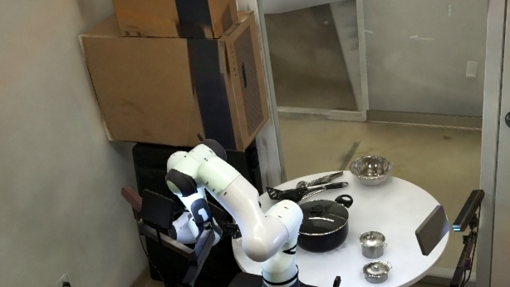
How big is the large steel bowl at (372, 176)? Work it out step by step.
Physical size ≈ 18.5 cm
Opposite edges: (349, 170), (391, 170)
Size in the image = 391 - 349 = 42 px
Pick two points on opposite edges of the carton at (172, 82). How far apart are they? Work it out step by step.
Physical size ≈ 80.5 cm
Opposite edges: (92, 84), (264, 81)
Size in the image = sqrt((264 - 92)^2 + (84 - 81)^2) = 172 px
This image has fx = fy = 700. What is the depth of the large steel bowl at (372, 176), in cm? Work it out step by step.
Depth = focal length * physical size / size in the image = 700 * 18.5 / 42 = 308.3 cm
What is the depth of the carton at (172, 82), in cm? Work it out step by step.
Depth = focal length * physical size / size in the image = 700 * 80.5 / 172 = 327.6 cm
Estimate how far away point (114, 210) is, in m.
3.606
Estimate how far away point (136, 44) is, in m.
3.068
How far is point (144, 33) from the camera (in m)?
3.024
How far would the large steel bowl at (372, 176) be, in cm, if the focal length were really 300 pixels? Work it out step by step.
Depth = focal length * physical size / size in the image = 300 * 18.5 / 42 = 132.1 cm
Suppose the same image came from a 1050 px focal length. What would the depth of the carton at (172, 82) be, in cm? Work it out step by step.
Depth = focal length * physical size / size in the image = 1050 * 80.5 / 172 = 491.4 cm
